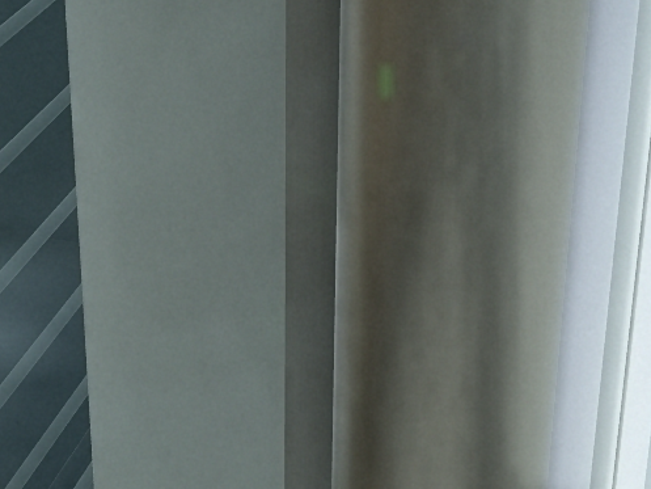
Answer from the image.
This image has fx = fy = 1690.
[INFO] pixel 96,481/pixel 478,414 closer to camera: Pixel 478,414.
[INFO] pixel 601,131 or pixel 89,291 farther away: Pixel 89,291.
[INFO] depth of pixel 172,372: 130 mm.
[INFO] est. distance pixel 89,291 to pixel 164,332: 6 mm.
[INFO] distance from pixel 601,131 to pixel 172,372: 52 mm.
[INFO] pixel 121,224 z distance from camera: 125 mm.
[INFO] pixel 164,332 depth from viewpoint: 129 mm.
